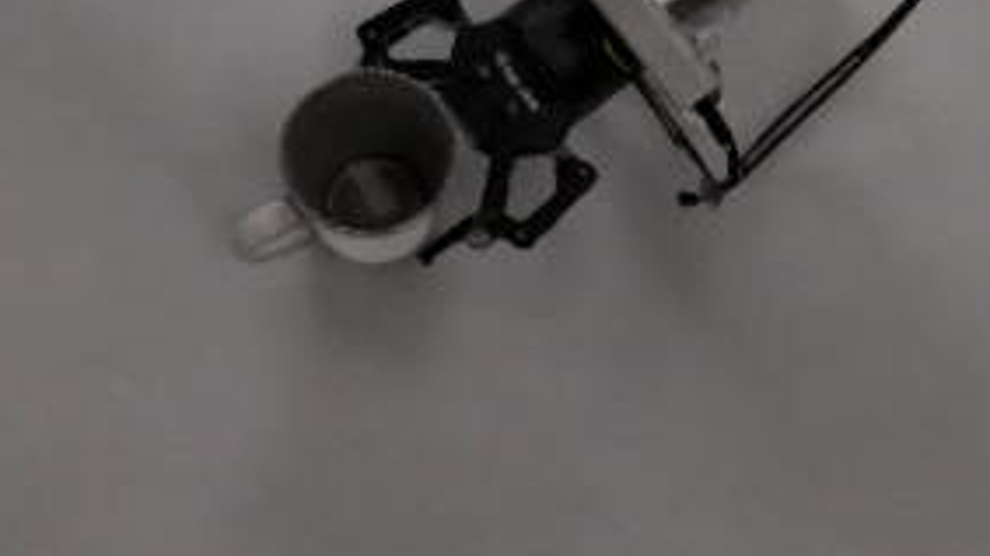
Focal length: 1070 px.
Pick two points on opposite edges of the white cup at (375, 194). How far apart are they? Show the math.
True size ≈ 8.1 cm
Endpoints: (280, 148), (433, 222)
Apparent size = √((433 − 280)² + (222 − 148)²) = 170 px
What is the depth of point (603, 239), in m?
0.650
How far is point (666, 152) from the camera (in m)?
0.672
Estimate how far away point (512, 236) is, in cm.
56.2
